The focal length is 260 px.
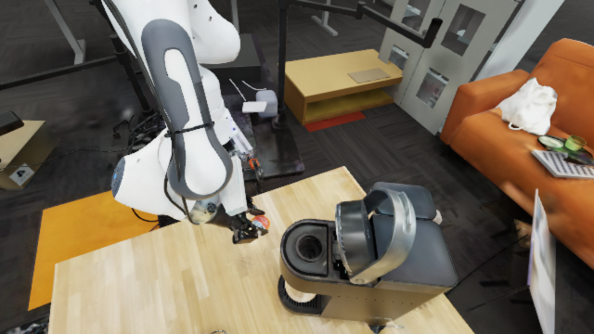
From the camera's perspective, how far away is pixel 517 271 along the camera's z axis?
5.002 ft

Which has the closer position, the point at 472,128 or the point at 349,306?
the point at 349,306

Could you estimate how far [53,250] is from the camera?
141.1 centimetres

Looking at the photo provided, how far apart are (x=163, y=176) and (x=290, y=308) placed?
0.426 metres

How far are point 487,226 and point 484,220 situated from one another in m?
0.049

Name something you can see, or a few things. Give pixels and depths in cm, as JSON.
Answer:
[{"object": "green cup", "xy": [571, 143], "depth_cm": 155.4}, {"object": "cloth bag", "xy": [526, 118], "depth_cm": 171.2}, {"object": "black coffee maker", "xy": [351, 260], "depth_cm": 37.8}, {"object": "striped slab", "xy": [551, 157], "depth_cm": 150.5}]

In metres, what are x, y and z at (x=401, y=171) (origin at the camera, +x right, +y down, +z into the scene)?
(0.807, 0.032, 1.985)

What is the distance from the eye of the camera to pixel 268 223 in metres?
0.677

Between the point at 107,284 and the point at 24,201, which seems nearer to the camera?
the point at 107,284

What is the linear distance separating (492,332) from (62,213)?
248.3 cm

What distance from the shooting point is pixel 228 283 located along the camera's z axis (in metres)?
0.675

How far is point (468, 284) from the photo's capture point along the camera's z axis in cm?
145.3

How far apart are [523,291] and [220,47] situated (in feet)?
6.412

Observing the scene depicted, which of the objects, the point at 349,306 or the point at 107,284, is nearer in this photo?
the point at 349,306

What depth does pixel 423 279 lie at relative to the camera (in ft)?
1.349

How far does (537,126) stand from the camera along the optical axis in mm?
1685

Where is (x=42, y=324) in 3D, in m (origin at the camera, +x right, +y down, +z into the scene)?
(-1.150, 0.710, 1.160)

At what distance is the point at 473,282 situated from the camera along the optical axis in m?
1.463
